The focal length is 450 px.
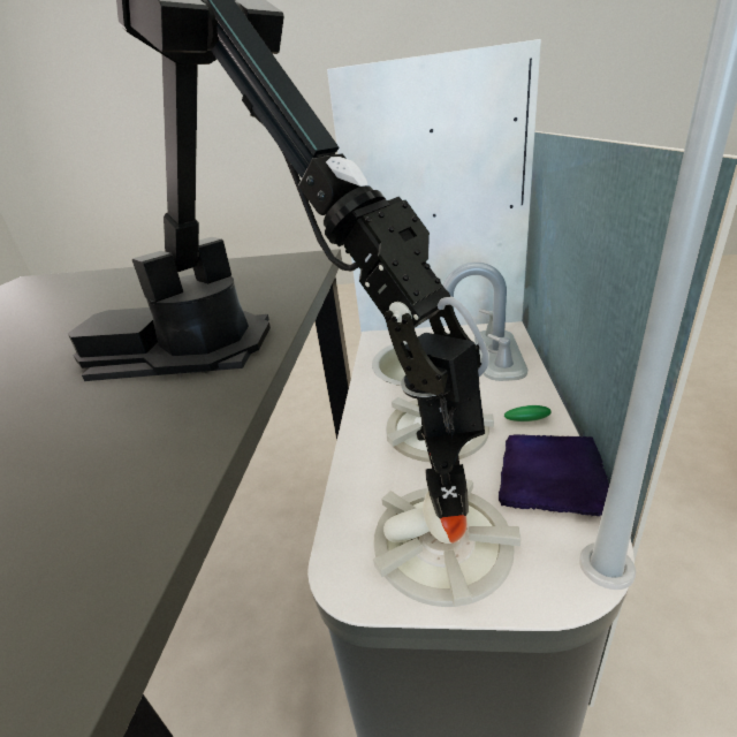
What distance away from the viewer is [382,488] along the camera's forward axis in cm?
49.3

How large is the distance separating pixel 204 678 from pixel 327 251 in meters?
0.964

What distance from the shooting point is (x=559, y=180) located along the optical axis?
0.562 meters

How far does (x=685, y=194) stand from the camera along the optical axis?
0.232 m

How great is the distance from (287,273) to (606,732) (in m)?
0.972

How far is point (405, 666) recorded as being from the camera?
15.81 inches

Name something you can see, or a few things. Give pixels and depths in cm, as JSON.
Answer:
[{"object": "green ellipsoid", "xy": [534, 411], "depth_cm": 55.3}, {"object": "purple cloth", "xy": [560, 472], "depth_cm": 46.0}]

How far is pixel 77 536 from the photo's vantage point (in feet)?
1.046

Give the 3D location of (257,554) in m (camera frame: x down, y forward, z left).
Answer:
(0.483, 1.162, 0.289)

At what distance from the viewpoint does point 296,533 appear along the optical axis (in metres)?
1.207

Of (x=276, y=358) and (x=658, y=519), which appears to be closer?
(x=276, y=358)

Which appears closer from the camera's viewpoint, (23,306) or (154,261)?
(154,261)

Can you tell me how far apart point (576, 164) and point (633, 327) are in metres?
0.226

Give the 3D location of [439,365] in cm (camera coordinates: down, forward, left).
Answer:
(-0.2, 30.4, -4.8)

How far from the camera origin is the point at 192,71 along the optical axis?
1.230 feet

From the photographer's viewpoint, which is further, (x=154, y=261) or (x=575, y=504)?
(x=154, y=261)

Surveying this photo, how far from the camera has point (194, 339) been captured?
1.697ft

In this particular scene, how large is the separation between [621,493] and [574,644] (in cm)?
13.5
